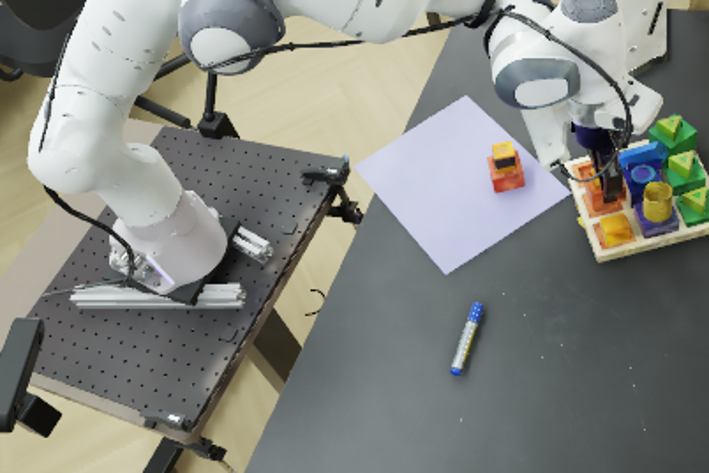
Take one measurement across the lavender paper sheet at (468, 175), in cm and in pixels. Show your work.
Actual size ≈ 25.9 cm
Edges: (400, 220), (518, 143)
Size in pixels = sqrt((518 - 400)^2 + (220 - 143)^2) = 141 px
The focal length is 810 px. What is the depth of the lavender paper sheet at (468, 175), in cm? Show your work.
Distance = focal length * actual size / size in pixels = 810 * 25.9 / 141 = 148.8 cm
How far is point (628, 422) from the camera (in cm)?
114.1
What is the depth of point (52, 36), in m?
2.440
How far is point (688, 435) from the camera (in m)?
1.112
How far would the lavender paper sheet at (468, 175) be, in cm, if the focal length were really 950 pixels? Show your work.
Distance = focal length * actual size / size in pixels = 950 * 25.9 / 141 = 174.5 cm
